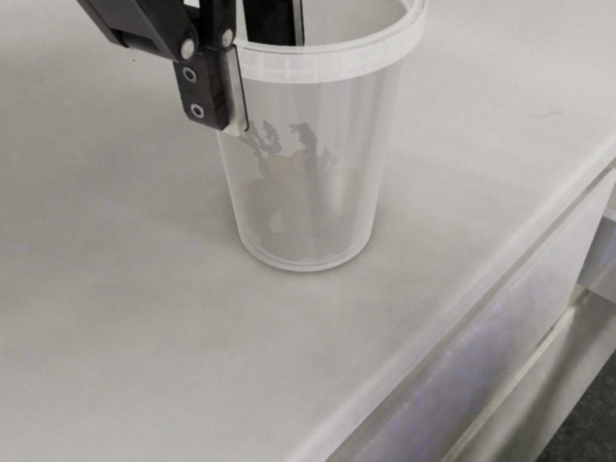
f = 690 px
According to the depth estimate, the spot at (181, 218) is 378 mm from the camera.
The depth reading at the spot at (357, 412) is 301 mm.
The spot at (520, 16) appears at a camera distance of 542 mm.
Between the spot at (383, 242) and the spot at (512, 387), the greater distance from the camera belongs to the spot at (512, 387).
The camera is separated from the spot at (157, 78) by 484 mm.
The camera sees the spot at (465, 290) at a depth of 343 mm.
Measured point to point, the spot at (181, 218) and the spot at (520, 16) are 332 mm apart.
